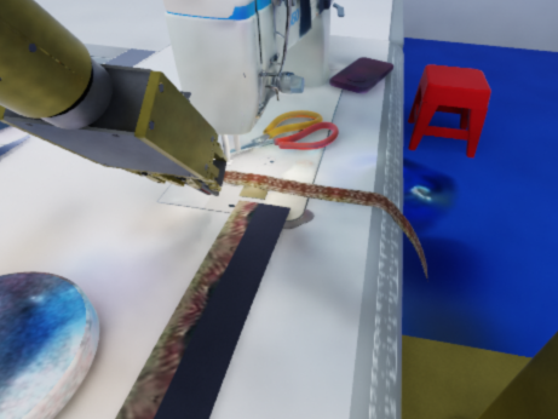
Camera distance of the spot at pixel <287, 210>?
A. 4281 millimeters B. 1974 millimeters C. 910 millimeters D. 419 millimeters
D
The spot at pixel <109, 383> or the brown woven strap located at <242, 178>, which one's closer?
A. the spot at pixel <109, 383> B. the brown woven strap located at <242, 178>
A
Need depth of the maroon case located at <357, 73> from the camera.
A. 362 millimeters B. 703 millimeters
B
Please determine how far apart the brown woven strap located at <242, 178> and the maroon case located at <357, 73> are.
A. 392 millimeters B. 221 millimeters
A
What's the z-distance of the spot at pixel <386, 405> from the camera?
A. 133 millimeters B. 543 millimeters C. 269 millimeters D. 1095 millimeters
C
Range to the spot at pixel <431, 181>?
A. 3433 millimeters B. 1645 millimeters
B
